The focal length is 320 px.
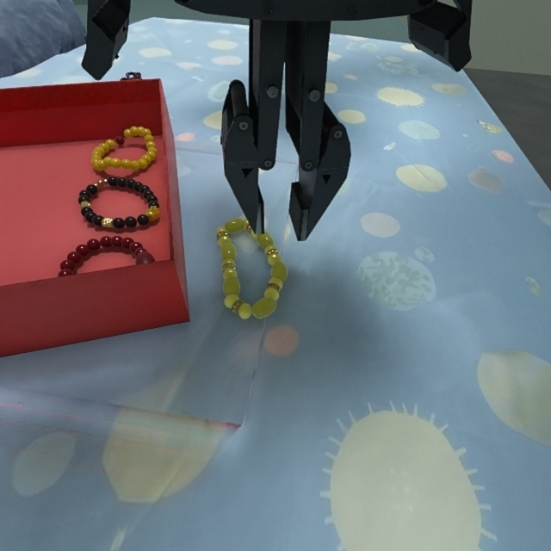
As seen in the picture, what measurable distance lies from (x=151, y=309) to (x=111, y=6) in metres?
0.124

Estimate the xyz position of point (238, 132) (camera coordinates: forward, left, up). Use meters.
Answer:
(0.120, 0.014, 0.054)

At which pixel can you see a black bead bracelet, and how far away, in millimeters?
[152, 207], 236 millimeters

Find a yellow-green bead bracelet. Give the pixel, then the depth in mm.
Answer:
(244, 311), 180 mm

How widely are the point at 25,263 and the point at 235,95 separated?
17.8 cm

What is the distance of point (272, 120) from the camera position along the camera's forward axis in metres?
0.119

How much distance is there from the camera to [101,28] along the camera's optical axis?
9.3 cm

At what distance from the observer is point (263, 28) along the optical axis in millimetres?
98

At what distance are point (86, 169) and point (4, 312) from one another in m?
0.185

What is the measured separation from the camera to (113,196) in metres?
0.257

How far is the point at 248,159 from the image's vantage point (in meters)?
0.130

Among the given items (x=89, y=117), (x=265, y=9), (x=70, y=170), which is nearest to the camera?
(x=265, y=9)

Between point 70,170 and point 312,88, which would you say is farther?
point 70,170

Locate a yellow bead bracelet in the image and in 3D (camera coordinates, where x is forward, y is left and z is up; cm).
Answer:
(98,159), at (27.7, 15.5, 10.1)

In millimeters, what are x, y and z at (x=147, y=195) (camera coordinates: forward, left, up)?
(247, 100, 62)

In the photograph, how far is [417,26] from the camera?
12.5 cm

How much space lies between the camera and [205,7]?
0.078 m

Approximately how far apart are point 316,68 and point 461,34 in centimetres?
5.1

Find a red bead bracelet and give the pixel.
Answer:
[141,256]

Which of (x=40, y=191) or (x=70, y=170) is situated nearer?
(x=40, y=191)

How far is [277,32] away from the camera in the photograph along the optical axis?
0.099 meters
